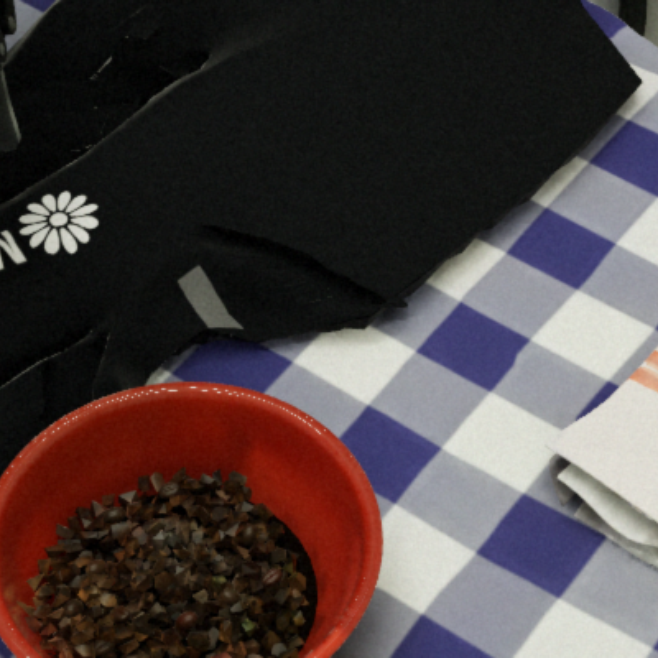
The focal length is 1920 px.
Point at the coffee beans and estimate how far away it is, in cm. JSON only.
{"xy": [189, 558], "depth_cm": 81.8}
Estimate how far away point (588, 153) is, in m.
1.018
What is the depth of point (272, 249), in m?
0.938
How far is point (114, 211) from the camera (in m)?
0.935
